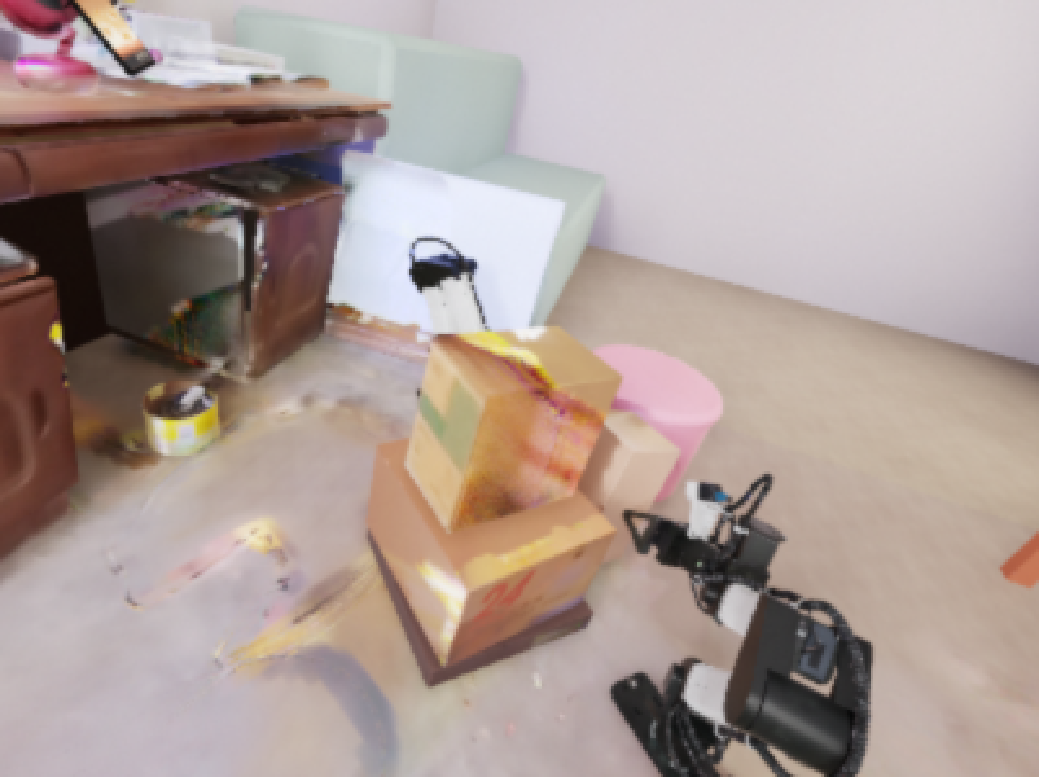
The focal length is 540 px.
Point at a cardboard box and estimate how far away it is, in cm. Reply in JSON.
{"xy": [478, 459], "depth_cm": 66.8}
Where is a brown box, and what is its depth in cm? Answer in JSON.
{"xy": [537, 545], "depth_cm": 75.7}
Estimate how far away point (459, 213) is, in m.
1.29
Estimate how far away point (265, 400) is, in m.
1.30
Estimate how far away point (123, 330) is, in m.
1.41
